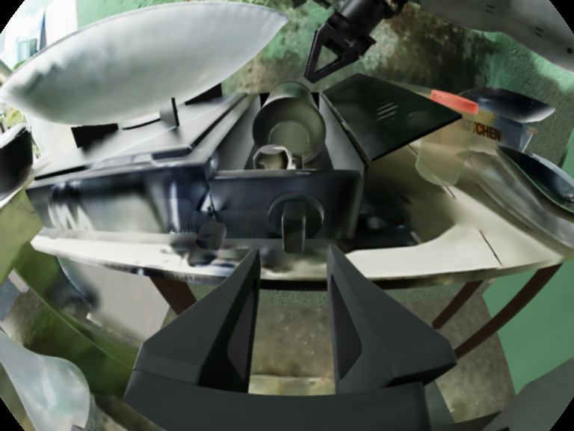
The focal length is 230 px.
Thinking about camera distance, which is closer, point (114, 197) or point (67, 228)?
point (114, 197)

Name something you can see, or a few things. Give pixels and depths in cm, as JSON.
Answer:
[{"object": "silver wok", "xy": [188, 37], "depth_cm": 10.6}, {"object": "grey gas canister", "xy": [303, 126], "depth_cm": 18.4}]

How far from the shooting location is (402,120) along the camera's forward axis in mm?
126

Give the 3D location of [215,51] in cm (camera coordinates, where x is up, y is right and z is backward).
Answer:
(11.8, -5.2, -13.5)

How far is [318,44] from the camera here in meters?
0.256

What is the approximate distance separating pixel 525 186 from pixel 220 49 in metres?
0.367

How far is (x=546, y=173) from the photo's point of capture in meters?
0.222

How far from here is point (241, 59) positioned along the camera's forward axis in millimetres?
177

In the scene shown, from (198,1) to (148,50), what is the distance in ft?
0.136

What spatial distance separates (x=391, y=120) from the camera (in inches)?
5.25

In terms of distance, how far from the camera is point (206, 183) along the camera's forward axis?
0.429ft

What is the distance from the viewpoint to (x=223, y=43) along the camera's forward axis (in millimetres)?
131

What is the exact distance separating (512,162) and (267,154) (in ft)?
1.011

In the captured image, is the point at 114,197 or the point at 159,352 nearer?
the point at 159,352

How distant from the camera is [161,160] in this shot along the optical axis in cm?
13.1

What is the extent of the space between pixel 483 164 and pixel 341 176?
33.3 cm

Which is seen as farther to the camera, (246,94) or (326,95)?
(246,94)

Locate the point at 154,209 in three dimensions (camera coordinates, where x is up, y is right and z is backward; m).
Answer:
(0.004, -0.091, -0.142)
